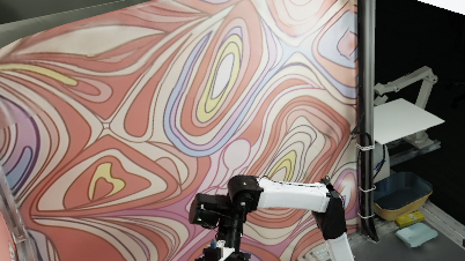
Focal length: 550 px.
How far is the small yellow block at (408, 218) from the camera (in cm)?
206.7
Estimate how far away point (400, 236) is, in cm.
188.9
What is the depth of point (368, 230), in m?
1.893
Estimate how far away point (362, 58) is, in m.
1.588
